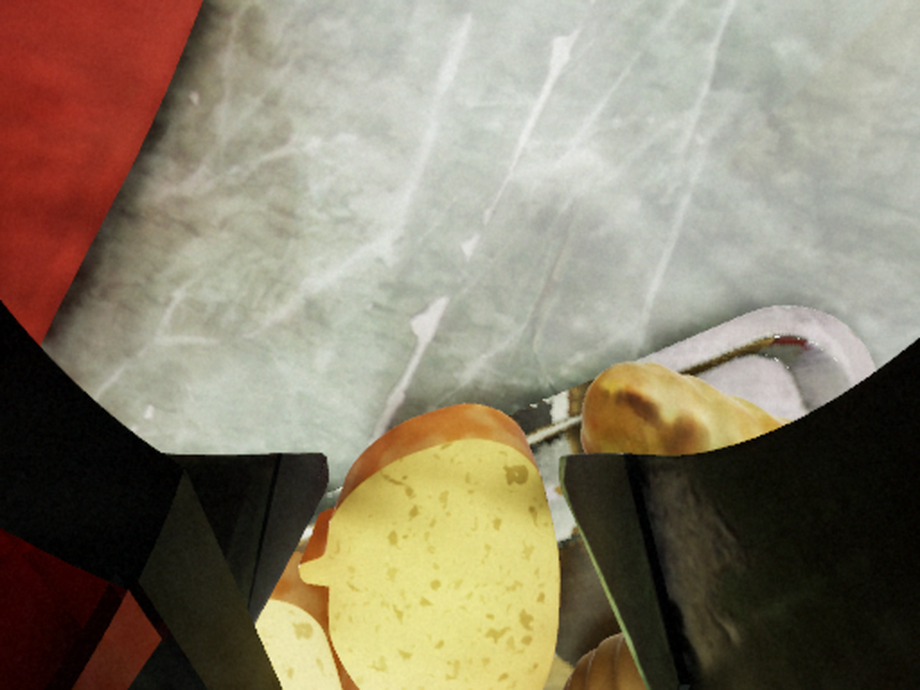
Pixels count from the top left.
[request] How much farther forward along the gripper's pointing direction is the spot at (x=248, y=38) than the fingertips?
A) 4.9 cm
B) 8.3 cm
[reply] B
[request] In this picture, the spot at (x=248, y=38) is left of the gripper or right?
A) left
B) right
[reply] A
[request] the move, not forward, that aims the claw at the spot at (x=793, y=38)?
A) 13.4 cm left / 13.9 cm down
B) 13.4 cm right / 13.9 cm up
C) 13.4 cm right / 13.9 cm down
D) 13.4 cm left / 13.9 cm up
[reply] B
